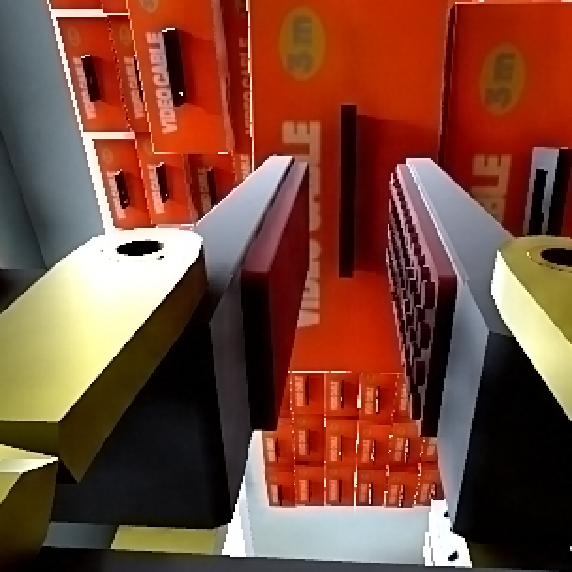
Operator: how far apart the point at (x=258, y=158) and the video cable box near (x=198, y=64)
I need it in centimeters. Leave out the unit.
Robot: 19.4
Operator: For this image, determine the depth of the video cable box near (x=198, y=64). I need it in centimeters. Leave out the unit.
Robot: 29.5
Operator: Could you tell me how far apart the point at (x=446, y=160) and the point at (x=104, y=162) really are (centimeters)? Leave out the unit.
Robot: 49.2
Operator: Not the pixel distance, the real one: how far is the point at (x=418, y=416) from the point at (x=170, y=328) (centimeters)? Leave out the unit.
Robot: 3.6
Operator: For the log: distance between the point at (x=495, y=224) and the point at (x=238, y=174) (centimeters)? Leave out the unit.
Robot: 50.6
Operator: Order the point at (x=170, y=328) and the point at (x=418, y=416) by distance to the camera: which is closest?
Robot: point at (x=170, y=328)
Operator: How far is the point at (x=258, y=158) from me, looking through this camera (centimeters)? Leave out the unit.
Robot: 12.9
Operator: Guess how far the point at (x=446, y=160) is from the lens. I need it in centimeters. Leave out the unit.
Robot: 12.7
